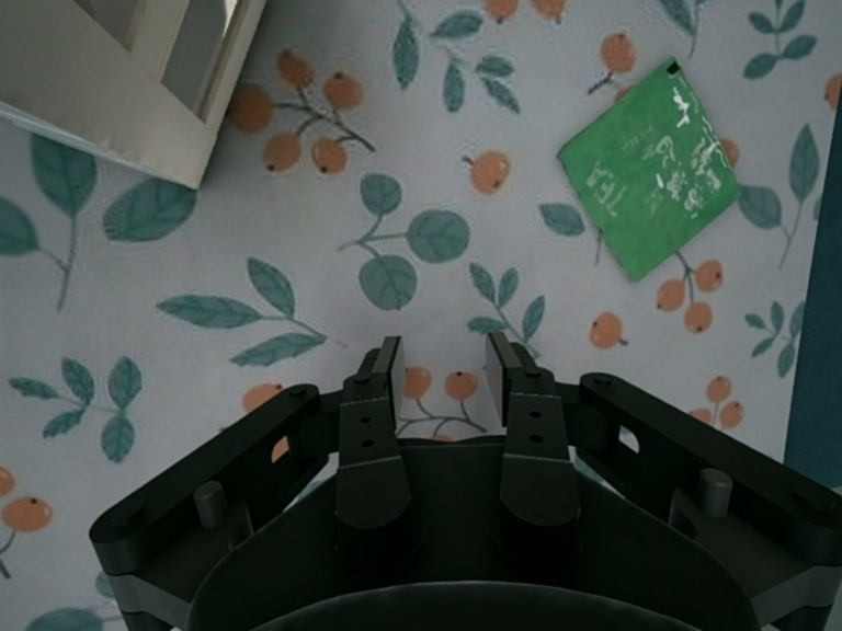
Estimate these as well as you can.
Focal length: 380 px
### How far left or right should I steer the arm to line up with the green tea bag packet? Measure in centimeters.
11.9 cm right.

### is it lined up with pixel x=331, y=252 within 4.2 cm or not
No.

### For the TCP to reach pixel x=796, y=110, what translation is needed in the TCP frame? Measure in centimeters.
22.6 cm right, then 11.6 cm up, then 13.9 cm forward.

### sideways move needed to align with pixel x=374, y=204? Measure in centimeters.
3.7 cm left.

### How far is it, along the gripper's heading, from the fingertips to pixel x=374, y=204? Measure in centimeters.
6.6 cm.

